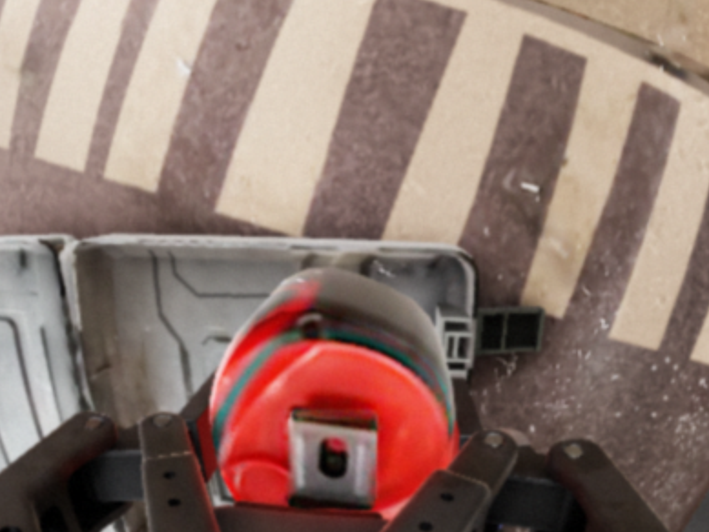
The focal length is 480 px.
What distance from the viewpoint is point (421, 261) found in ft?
0.815

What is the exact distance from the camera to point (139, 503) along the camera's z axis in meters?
0.302

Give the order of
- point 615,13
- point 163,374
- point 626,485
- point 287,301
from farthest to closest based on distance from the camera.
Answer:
point 163,374 → point 615,13 → point 287,301 → point 626,485

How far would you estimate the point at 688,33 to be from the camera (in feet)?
0.716

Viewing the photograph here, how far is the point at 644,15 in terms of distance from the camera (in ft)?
0.723

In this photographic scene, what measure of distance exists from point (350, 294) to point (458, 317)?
0.118 meters

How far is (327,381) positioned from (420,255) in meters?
0.141

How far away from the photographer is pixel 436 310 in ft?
0.839

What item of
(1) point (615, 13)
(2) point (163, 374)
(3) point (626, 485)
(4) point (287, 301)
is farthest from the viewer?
(2) point (163, 374)

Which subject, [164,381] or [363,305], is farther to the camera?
[164,381]

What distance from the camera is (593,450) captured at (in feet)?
0.312

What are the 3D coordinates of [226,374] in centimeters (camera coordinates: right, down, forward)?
(-3.3, 2.8, 11.7)

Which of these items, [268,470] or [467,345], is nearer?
[268,470]

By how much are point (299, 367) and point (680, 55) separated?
0.285 metres

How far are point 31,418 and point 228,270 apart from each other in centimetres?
22.4

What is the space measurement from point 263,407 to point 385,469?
1.41 inches

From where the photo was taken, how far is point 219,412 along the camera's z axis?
0.119m

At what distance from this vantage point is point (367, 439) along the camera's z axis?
0.111 m

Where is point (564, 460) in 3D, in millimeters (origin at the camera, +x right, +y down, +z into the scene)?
(46, 44, 94)

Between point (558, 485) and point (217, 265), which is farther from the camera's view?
point (217, 265)

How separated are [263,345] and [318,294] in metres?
0.018

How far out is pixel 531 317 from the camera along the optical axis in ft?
0.828

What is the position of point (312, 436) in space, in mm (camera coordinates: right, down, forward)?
(-11, 42, 112)
